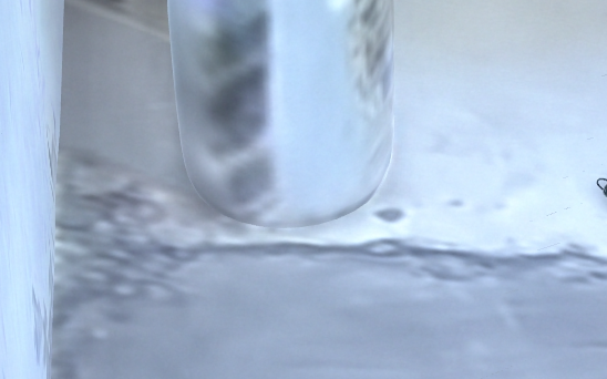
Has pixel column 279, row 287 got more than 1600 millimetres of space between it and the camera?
No.
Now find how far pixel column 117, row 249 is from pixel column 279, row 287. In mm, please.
About 66 millimetres.
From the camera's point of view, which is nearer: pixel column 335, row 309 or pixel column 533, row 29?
Pixel column 335, row 309.
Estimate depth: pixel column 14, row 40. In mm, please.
About 802 millimetres.
